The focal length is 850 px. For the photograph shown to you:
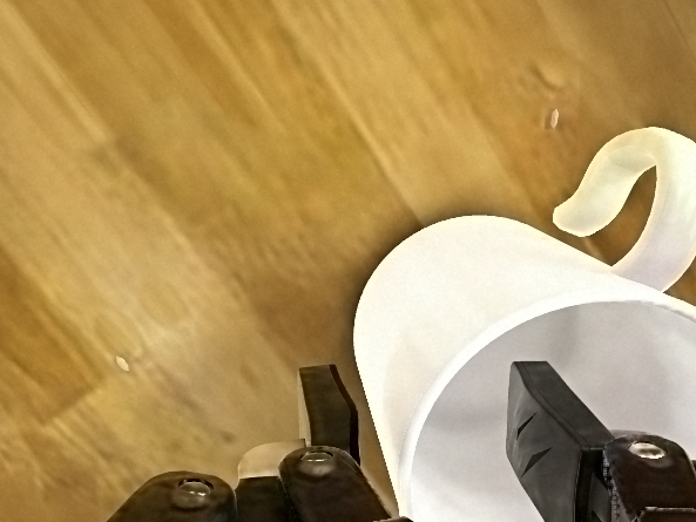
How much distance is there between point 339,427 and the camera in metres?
0.139

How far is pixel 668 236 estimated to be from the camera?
16.0 cm

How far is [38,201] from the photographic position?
8.46 inches

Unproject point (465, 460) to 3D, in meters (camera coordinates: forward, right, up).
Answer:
(0.228, 0.031, -0.053)

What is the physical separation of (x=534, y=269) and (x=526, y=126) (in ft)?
0.231

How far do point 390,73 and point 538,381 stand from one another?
0.096 metres

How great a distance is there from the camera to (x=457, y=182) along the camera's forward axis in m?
0.230

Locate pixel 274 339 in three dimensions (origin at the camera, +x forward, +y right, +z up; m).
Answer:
(0.234, -0.021, -0.022)

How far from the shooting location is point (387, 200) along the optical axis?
0.750 ft

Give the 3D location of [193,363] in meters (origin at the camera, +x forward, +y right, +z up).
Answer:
(0.233, -0.043, -0.028)

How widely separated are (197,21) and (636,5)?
0.366ft

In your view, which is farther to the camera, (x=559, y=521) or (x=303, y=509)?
(x=559, y=521)

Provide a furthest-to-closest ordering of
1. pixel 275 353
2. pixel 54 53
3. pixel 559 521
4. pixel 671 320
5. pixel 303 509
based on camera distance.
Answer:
pixel 275 353, pixel 54 53, pixel 671 320, pixel 559 521, pixel 303 509

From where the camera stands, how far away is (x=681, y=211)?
16.0cm

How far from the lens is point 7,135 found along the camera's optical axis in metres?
0.209

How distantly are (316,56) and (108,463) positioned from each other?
12.7 cm

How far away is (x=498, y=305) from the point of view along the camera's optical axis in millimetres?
158

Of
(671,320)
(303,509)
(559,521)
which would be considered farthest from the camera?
(671,320)

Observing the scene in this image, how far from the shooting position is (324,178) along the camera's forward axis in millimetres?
224

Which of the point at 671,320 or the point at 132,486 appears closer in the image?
the point at 671,320

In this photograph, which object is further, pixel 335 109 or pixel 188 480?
pixel 335 109

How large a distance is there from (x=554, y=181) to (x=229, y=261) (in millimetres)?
90

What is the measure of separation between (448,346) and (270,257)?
83mm
